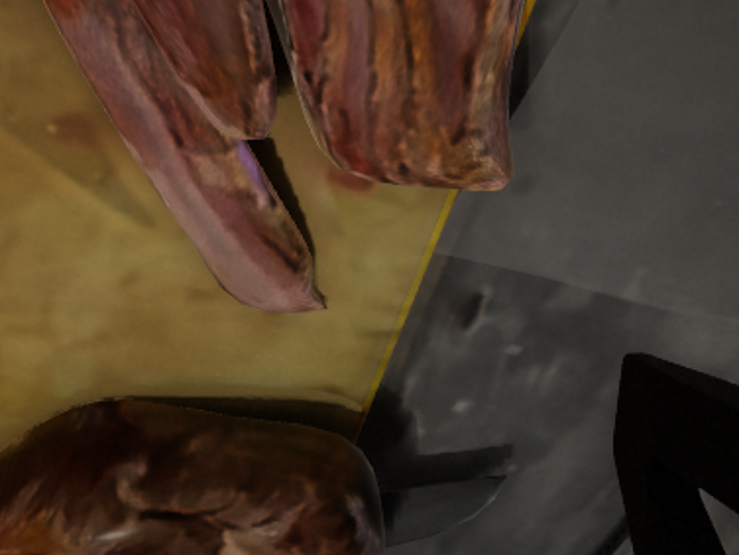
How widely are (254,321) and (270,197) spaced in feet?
0.200

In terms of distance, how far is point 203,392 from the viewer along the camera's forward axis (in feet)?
1.390

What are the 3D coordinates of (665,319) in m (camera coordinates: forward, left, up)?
(0.438, -0.101, -0.014)

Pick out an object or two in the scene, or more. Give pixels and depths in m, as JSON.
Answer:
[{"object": "pink meat strip", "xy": [213, 180], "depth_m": 0.348}]

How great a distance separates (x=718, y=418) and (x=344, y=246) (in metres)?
0.267

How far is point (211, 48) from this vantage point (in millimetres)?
307

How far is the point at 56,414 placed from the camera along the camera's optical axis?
1.396 ft

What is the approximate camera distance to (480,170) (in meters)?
0.345

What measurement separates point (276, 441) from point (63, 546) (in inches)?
2.98

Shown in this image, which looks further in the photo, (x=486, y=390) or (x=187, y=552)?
(x=486, y=390)

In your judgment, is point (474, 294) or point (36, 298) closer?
point (36, 298)

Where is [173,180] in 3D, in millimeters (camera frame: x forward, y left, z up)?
(351, 55, 27)

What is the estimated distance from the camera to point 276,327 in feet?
1.333

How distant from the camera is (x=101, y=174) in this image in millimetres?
361

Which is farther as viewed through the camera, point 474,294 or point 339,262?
point 474,294

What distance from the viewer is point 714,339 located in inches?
17.56

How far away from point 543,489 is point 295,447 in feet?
0.406

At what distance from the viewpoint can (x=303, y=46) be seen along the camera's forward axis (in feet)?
1.057
